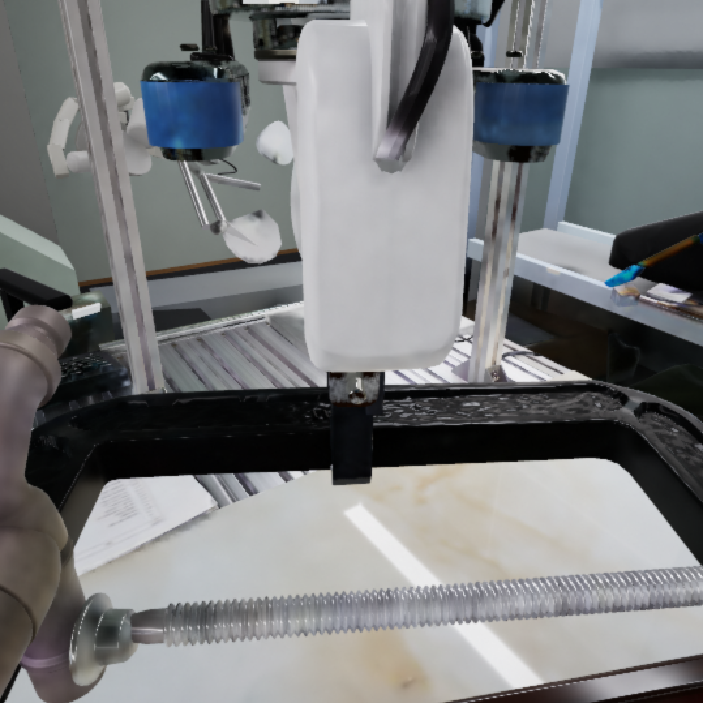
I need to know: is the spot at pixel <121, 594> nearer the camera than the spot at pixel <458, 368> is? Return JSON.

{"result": true}

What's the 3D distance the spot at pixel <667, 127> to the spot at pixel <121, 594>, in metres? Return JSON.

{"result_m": 1.953}

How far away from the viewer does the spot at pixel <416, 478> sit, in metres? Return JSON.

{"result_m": 0.590}

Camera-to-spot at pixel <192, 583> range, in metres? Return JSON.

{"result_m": 0.466}

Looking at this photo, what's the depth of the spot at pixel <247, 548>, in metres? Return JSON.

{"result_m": 0.501}

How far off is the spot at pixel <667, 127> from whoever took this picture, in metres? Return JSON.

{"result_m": 1.746}

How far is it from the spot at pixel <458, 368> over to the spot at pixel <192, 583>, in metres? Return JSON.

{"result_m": 0.459}

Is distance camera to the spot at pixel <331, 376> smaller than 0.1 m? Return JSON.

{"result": false}

